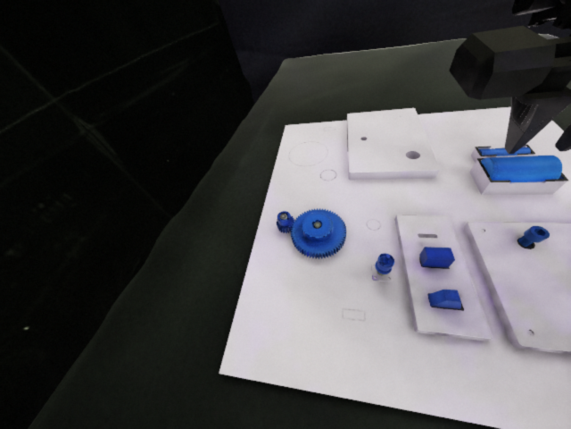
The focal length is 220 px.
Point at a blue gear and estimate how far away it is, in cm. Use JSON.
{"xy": [281, 223], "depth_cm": 25.4}
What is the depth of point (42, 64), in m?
0.52
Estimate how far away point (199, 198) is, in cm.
33.6
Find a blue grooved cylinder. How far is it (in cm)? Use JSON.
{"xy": [386, 264], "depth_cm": 19.3}
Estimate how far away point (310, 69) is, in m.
0.58
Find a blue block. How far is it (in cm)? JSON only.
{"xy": [448, 295], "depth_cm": 17.0}
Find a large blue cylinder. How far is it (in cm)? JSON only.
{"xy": [525, 166], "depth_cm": 22.6}
